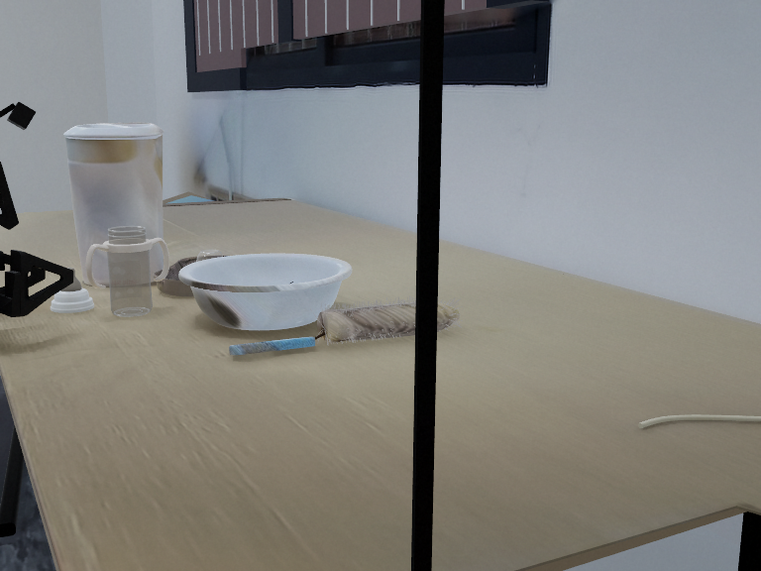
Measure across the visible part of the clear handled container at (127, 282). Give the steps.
True span ≈ 11.2 cm
Edge pixels: (127, 226), (127, 316)
Span in the image = 316 − 226 = 90 px
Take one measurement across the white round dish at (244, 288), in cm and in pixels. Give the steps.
True span ≈ 16.4 cm
Edge pixels: (192, 291), (337, 291)
Span in the image = 337 − 192 = 145 px
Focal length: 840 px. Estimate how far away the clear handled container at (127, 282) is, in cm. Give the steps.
Distance = focal length × true span ÷ span in the image = 840 × 11.2 ÷ 90 = 104.5 cm
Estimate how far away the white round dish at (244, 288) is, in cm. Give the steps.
Distance = focal length × true span ÷ span in the image = 840 × 16.4 ÷ 145 = 95.0 cm
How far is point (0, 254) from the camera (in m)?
0.873
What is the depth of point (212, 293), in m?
0.927
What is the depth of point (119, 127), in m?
1.150
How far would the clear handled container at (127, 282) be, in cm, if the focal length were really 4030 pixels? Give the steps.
Distance = focal length × true span ÷ span in the image = 4030 × 11.2 ÷ 90 = 501.5 cm
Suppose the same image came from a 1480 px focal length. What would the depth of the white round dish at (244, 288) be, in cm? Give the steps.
Distance = focal length × true span ÷ span in the image = 1480 × 16.4 ÷ 145 = 167.4 cm
